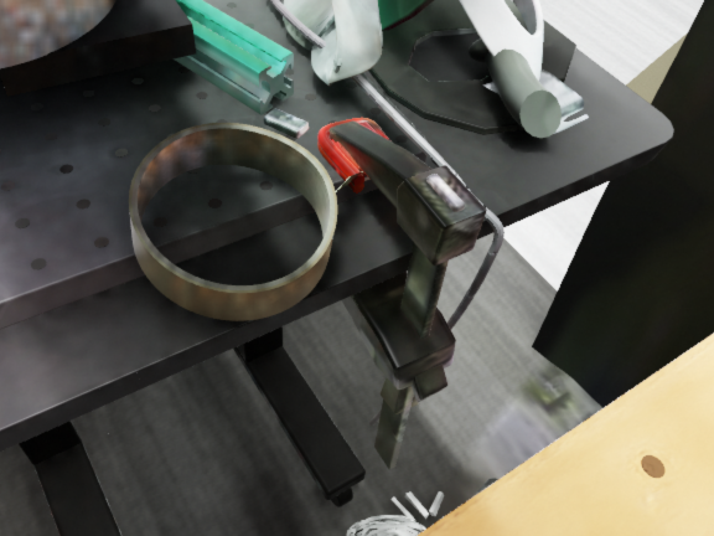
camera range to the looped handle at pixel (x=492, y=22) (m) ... 0.380
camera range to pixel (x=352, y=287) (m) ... 0.310
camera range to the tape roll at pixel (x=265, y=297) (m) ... 0.269
